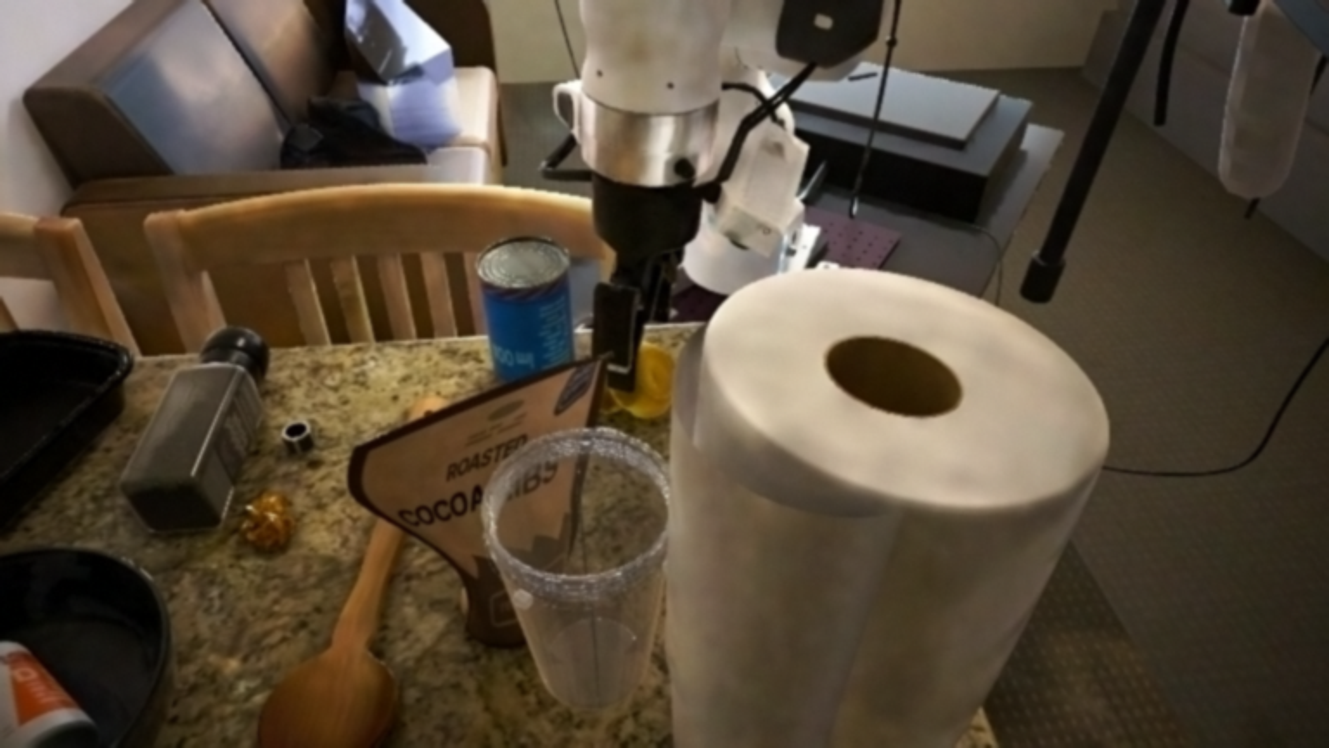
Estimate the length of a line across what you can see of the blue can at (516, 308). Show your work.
Real size ≈ 7.1 cm
Edge pixels: (484, 314), (572, 300)
Apparent size = √((572 - 484)² + (314 - 300)²) = 89 px
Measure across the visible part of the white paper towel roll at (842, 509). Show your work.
Real size ≈ 14.0 cm
Edge pixels: (668, 505), (1079, 516)
Apparent size = √((1079 - 668)² + (516 - 505)²) = 411 px
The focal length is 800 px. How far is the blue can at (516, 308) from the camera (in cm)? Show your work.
Distance = focal length · real size / apparent size = 800 · 7.1 / 89 = 63.8 cm
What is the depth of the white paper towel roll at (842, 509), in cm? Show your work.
Distance = focal length · real size / apparent size = 800 · 14.0 / 411 = 27.3 cm
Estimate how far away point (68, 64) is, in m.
1.50
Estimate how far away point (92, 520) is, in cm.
58.3
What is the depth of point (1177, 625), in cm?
162.4
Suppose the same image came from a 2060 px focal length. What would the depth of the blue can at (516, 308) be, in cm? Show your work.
Distance = focal length · real size / apparent size = 2060 · 7.1 / 89 = 164.3 cm
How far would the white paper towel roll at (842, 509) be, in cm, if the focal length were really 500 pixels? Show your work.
Distance = focal length · real size / apparent size = 500 · 14.0 / 411 = 17.0 cm
